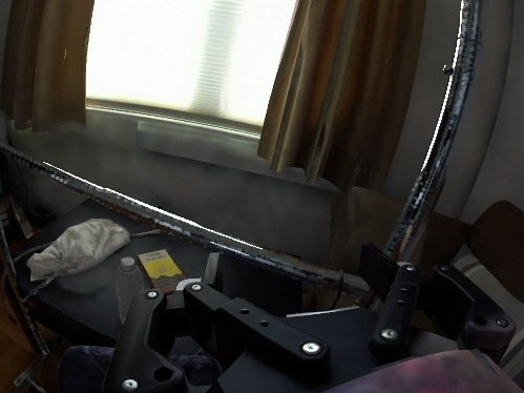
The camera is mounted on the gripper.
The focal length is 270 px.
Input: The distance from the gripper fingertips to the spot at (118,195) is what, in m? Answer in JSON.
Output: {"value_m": 0.203}
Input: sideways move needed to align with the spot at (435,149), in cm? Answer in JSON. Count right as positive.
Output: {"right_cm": 11.7}
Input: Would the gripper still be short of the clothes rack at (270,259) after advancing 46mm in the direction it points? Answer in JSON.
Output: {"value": true}
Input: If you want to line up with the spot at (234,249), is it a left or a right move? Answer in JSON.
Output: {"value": "left"}
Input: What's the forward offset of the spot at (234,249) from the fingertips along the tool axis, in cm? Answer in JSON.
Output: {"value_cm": 7.5}
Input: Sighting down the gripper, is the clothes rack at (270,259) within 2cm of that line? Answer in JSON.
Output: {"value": false}
